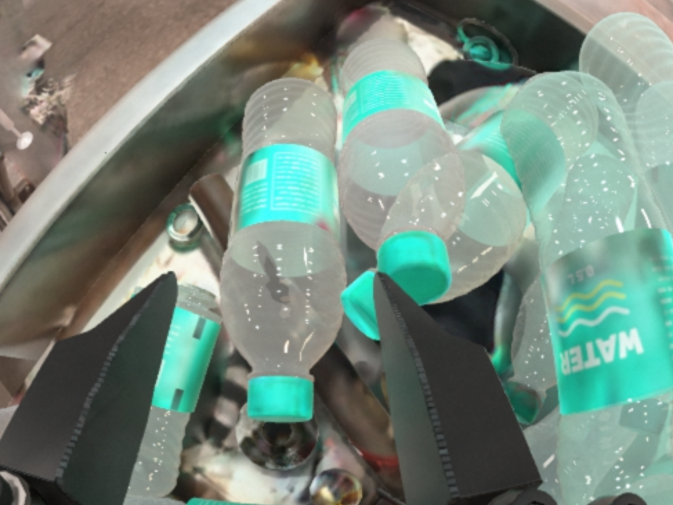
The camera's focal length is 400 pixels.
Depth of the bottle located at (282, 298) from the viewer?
0.173 meters.
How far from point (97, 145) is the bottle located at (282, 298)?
0.144 meters.
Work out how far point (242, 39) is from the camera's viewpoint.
0.239 meters.
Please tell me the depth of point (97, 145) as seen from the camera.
0.199 meters.
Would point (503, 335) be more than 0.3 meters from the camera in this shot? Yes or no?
No.
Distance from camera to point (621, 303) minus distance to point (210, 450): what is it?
-0.106 meters.
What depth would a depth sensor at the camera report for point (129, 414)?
0.059 meters.
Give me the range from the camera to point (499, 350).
0.238 meters.
